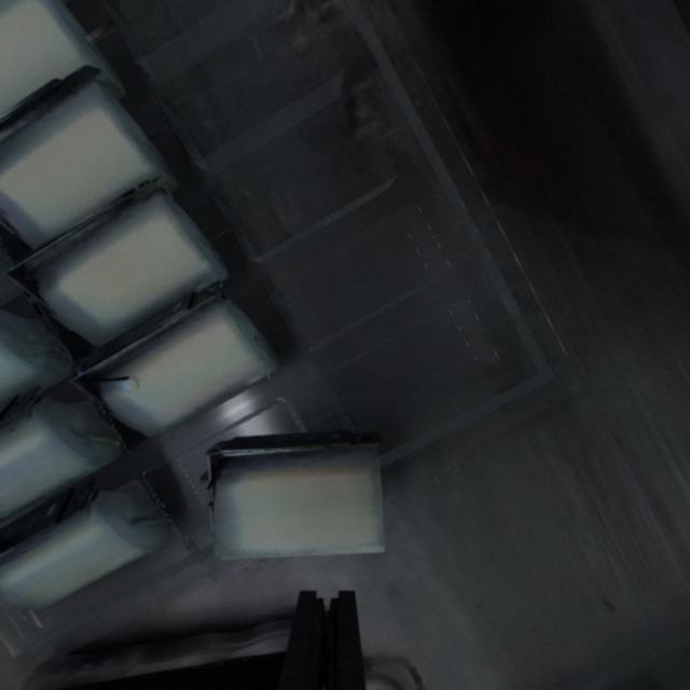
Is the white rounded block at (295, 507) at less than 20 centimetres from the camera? Yes
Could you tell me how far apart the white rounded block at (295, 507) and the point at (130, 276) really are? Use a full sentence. Between the white rounded block at (295, 507) and the point at (130, 276), the distance is 11.7 centimetres.
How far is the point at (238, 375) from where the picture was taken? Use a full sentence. The point at (238, 375) sits 14.5 centimetres from the camera.
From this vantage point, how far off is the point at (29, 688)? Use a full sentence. The scene depth at the point at (29, 688) is 16.9 centimetres.
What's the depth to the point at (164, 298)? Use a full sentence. Along the camera's viewing axis, the point at (164, 298) is 14.6 centimetres out.
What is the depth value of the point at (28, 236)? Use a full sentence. From the lens, the point at (28, 236) is about 14.3 centimetres away.
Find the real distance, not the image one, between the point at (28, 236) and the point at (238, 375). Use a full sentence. The segment joining the point at (28, 236) and the point at (238, 375) has a length of 11.0 centimetres.
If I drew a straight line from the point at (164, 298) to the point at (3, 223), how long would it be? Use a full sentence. Measured in 3D, the distance from the point at (164, 298) to the point at (3, 223) is 7.2 centimetres.
